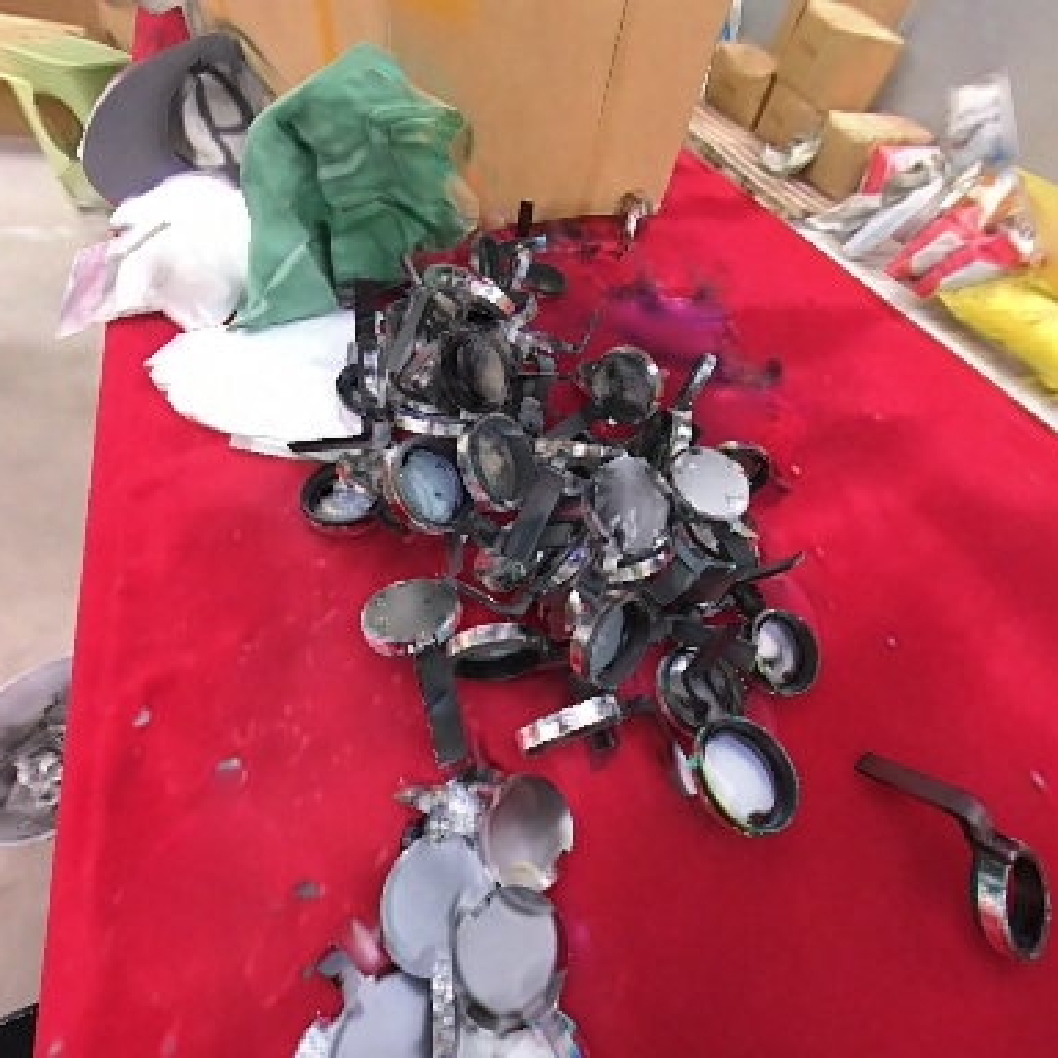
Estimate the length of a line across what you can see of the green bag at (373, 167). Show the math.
Physical size ~ 26.7 cm
Opposite edges: (248, 251), (459, 110)
Size in pixels = sqrt((459 - 248)**2 + (251 - 110)**2) = 254 px
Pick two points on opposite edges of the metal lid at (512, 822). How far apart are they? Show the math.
Physical size ~ 5.7 cm
Opposite edges: (479, 831), (567, 809)
Size in pixels = sqrt((567 - 479)**2 + (831 - 809)**2) = 91 px
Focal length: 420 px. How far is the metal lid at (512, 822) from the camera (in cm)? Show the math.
Depth = focal length * physical size / size in pixels = 420 * 5.7 / 91 = 26.3 cm
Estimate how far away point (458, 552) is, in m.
0.34
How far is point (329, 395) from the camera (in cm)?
41.3
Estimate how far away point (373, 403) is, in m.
0.39
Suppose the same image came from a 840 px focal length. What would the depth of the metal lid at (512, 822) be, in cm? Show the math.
Depth = focal length * physical size / size in pixels = 840 * 5.7 / 91 = 52.6 cm
